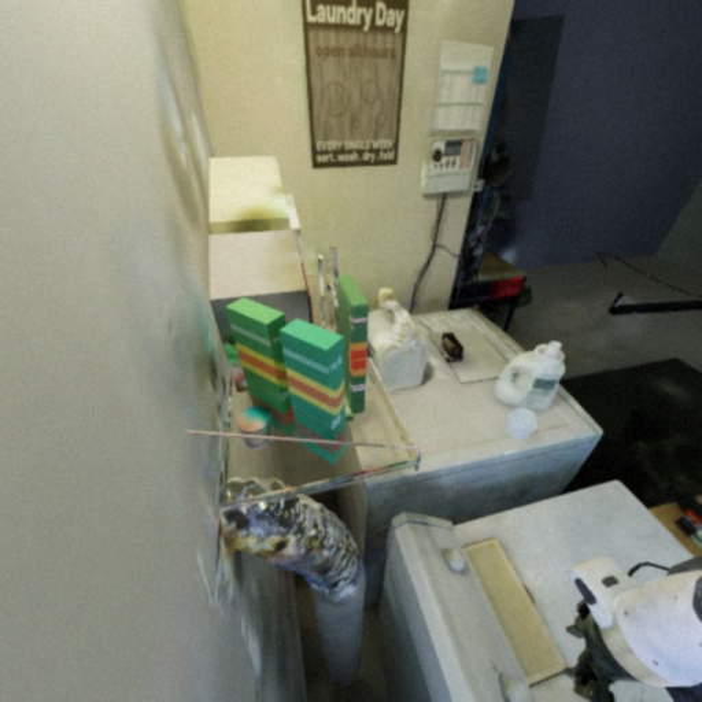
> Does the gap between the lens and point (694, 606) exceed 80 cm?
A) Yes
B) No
B) No
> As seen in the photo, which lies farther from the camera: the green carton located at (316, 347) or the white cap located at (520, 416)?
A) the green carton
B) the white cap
B) the white cap
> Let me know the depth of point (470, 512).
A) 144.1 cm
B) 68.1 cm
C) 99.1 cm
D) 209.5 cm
C) 99.1 cm
